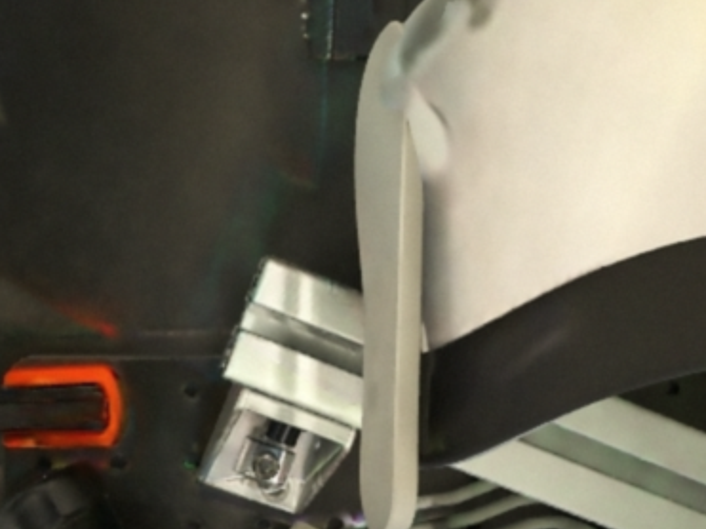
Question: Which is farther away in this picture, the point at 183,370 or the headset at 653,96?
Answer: The more distant is the point at 183,370.

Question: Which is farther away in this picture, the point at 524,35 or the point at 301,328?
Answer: The more distant is the point at 301,328.

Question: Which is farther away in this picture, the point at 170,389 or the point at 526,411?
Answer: The more distant is the point at 170,389.

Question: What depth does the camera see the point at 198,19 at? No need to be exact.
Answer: Its depth is about 34 cm.

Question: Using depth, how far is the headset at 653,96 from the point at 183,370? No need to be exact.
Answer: Around 19 cm.

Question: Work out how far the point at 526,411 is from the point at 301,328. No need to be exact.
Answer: It's about 13 cm.

